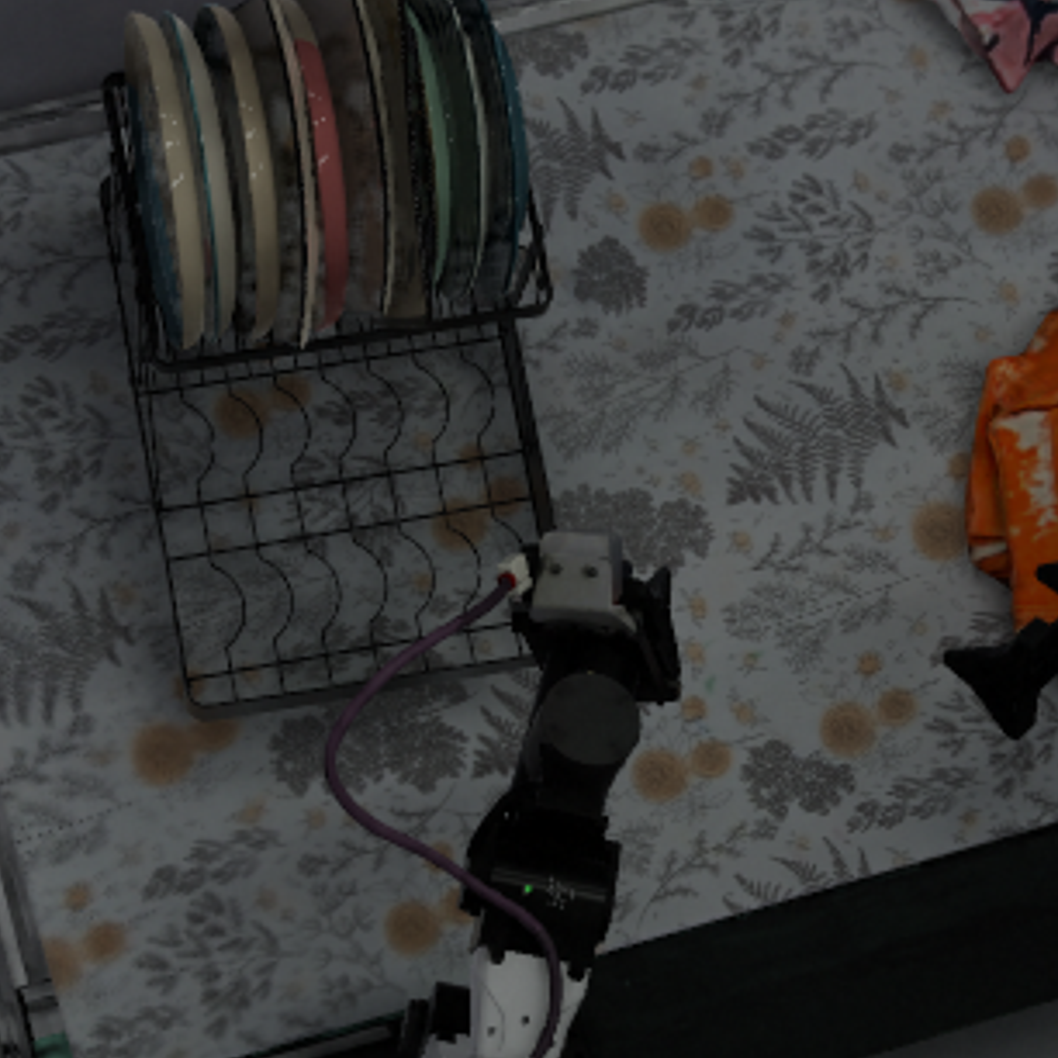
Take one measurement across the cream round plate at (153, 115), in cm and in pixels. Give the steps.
Actual span ~ 20.1 cm
Edge pixels: (145, 14), (186, 349)
Apparent span = sqrt((186 - 145)**2 + (349 - 14)**2) = 337 px
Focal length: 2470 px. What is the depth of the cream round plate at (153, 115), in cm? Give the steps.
Depth = focal length * actual span / apparent span = 2470 * 20.1 / 337 = 147.3 cm
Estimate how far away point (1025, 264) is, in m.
1.918
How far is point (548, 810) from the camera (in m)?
1.380
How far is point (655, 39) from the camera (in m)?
1.927
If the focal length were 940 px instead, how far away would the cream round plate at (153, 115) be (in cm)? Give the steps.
Depth = focal length * actual span / apparent span = 940 * 20.1 / 337 = 56.1 cm
